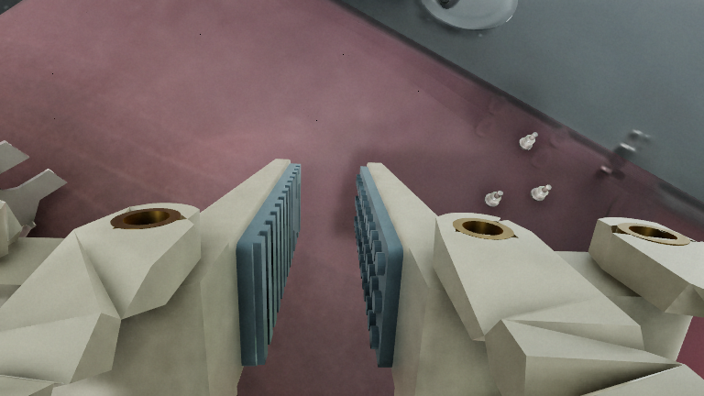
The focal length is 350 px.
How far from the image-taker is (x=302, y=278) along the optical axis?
0.133 meters

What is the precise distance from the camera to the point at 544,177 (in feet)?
0.513

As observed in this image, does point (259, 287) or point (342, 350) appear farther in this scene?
point (342, 350)

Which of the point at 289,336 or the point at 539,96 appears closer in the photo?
the point at 289,336

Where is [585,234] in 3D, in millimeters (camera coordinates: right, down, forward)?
(99, 15, 148)

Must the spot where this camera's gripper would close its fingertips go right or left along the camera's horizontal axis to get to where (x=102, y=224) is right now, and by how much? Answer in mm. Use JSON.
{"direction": "left", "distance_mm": 16}

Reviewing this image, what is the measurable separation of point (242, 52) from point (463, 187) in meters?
0.123

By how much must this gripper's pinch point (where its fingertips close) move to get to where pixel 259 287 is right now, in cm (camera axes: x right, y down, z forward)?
(-0.5, 1.1, -5.0)

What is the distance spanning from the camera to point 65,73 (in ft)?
0.522

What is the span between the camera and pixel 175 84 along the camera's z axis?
16.1 centimetres

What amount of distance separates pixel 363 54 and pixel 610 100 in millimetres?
129

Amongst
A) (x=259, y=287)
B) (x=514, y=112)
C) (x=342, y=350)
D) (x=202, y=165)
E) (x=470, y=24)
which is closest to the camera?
(x=259, y=287)

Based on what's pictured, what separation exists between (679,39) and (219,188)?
0.859 feet

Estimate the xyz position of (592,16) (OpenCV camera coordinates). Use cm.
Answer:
(13.9, -10.5, 20.1)

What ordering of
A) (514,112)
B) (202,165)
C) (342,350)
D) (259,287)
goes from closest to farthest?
1. (259,287)
2. (342,350)
3. (202,165)
4. (514,112)

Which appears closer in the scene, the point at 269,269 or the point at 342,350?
the point at 269,269

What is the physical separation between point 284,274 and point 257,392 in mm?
73

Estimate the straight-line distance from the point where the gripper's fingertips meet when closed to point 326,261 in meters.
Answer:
0.047

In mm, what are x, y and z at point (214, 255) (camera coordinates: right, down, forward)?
(-15, 6, 37)

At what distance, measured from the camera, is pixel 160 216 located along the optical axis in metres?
0.036

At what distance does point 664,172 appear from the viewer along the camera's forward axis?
165 mm

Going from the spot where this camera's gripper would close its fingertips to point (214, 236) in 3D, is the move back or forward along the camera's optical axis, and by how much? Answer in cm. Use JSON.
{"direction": "back", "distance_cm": 5.3}

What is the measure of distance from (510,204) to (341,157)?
0.076 m

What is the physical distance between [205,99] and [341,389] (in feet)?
0.438

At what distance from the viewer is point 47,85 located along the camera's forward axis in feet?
0.513

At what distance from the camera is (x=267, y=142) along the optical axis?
0.503ft

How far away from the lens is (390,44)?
0.179 meters
